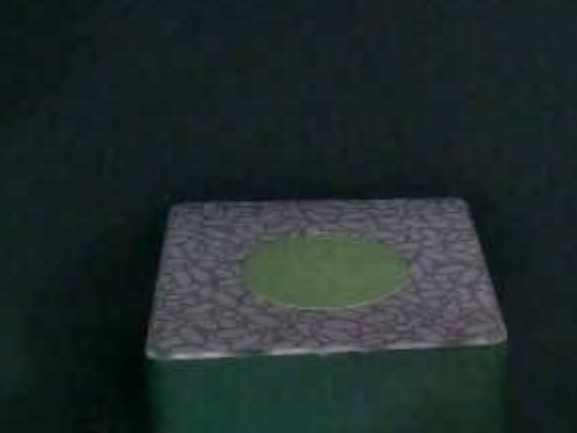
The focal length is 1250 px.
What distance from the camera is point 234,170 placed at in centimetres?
15.7

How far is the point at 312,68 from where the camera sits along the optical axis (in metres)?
0.151

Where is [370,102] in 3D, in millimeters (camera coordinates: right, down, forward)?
(10, -14, 153)

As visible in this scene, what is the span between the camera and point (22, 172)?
0.517 ft

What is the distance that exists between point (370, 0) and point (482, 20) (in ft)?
0.045

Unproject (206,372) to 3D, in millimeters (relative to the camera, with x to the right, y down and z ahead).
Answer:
(-8, 15, 125)

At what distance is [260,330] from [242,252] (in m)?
0.018

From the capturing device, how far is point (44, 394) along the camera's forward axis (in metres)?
0.172

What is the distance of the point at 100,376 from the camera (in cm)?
17.1

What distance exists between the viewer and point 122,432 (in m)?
0.175

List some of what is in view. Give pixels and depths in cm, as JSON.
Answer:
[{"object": "green block", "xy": [300, 316], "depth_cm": 13.0}]

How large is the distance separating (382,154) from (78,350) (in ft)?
0.160

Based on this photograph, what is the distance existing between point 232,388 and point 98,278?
0.044 metres

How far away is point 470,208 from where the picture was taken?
160 mm

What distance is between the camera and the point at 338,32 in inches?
5.88
